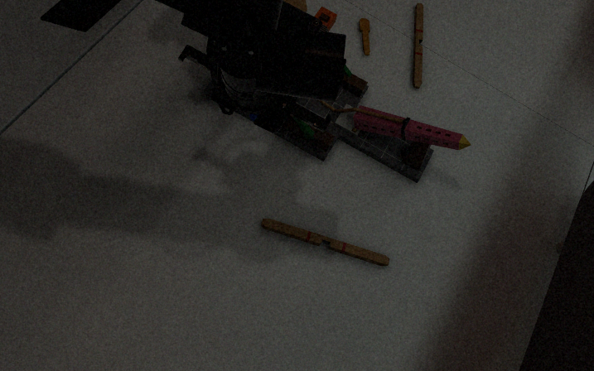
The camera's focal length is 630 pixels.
The direct distance between the bar seen at [377, 258] and pixel [261, 195] works out to 17.0 cm.
From the viewpoint of this photo, the bar seen at [377, 258] is 79.9 cm away.
The estimated depth of pixel [207, 228] from the camera is 78.8 cm.
Measured in 3D, the distance from pixel [226, 347] to pixel [56, 265] is 21.5 cm.
